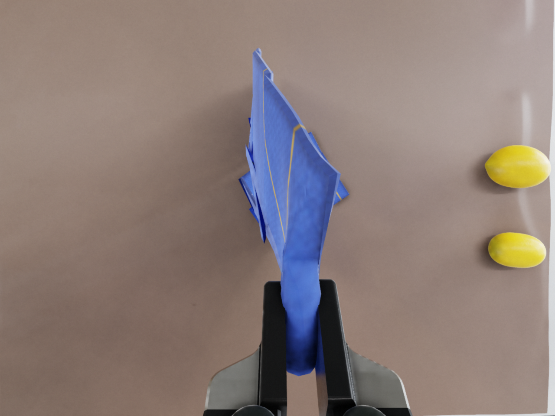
farther target (the blue denim garment at column 298, row 171, the yellow lemon at column 525, row 252): yellow lemon
real distance the yellow lemon at column 525, row 252 to the blue denim garment at column 298, row 171 (cm): 60
camera-to-spot at pixel column 288, row 298 distance (cm): 10
camera range to the spot at pixel column 280, row 61 (cm): 60
the spot at pixel column 314, row 211 depth (cm): 10
